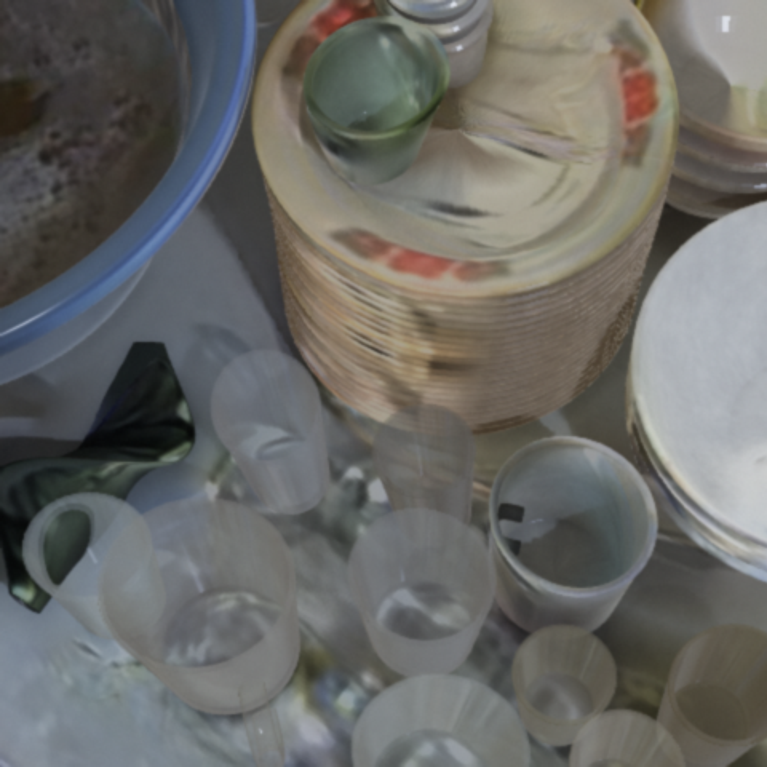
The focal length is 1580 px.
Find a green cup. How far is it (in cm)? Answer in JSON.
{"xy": [358, 90], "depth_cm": 75.3}
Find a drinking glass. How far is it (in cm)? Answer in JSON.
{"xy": [440, 574], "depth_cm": 81.2}
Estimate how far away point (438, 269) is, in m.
0.707
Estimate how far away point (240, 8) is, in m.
0.793
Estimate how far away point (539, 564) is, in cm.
83.3
